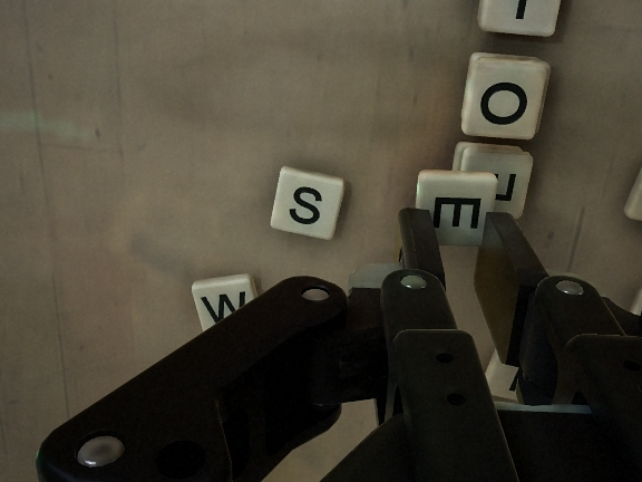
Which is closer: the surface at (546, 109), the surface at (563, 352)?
Going with the surface at (563, 352).

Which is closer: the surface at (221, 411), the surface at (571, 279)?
Going with the surface at (221, 411).

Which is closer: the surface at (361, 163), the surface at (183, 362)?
Going with the surface at (183, 362).

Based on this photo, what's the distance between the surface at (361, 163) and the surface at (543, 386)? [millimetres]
The distance is about 88 millimeters.

